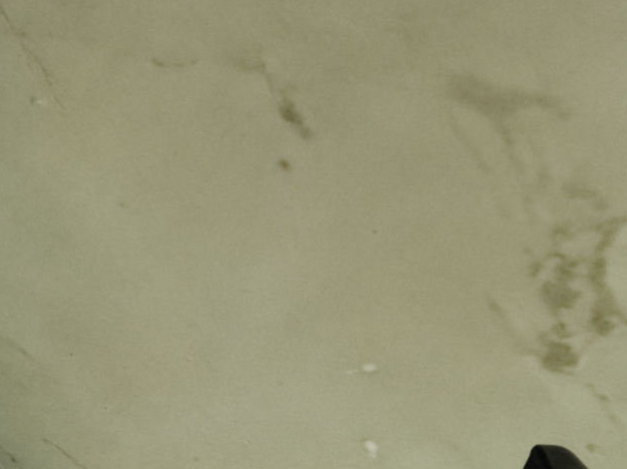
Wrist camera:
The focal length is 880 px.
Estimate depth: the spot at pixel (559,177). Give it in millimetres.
280
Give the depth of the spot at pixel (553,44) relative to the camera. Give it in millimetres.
252
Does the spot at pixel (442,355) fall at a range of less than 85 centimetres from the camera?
Yep
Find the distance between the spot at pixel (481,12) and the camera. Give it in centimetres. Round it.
25
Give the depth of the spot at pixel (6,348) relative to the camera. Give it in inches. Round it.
17
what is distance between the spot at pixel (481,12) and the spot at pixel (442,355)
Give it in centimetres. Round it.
14
